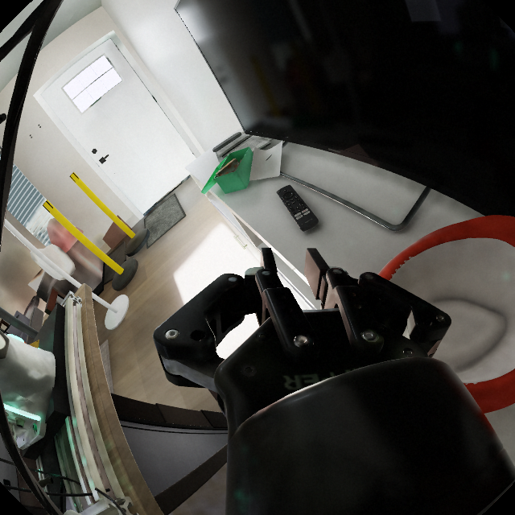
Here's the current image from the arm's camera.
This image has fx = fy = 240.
Operator: If I wanted my jaws lined up with the black tv remote at (287, 194), how far would I slide sideways (cm)? Answer in JSON. Positive means right.
Robot: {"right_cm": 5.6}
Operator: Work out how far left or right pixel (431, 283) is from the claw. [cm] Answer in JSON. Positive means right.
Robot: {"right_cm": 19.6}
Operator: how much distance between gripper fingers and pixel (346, 150)
[cm] Answer in JSON.
Robot: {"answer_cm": 39.4}
Operator: Report the horizontal and vertical correction that brings the gripper in line with pixel (403, 119). [cm] Answer in JSON. Count right and down as positive.
Robot: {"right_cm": 20.7, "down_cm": -15.5}
Operator: find the forward offset of the black tv remote at (287, 194) from the fingertips along the gripper's axis
[cm] Answer in JSON.
Robot: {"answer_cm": 35.5}
Operator: How far is pixel (431, 283) in front of your fingers, counting only the gripper's forward direction (cm)? Answer in JSON.
Robot: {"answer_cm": 3.9}
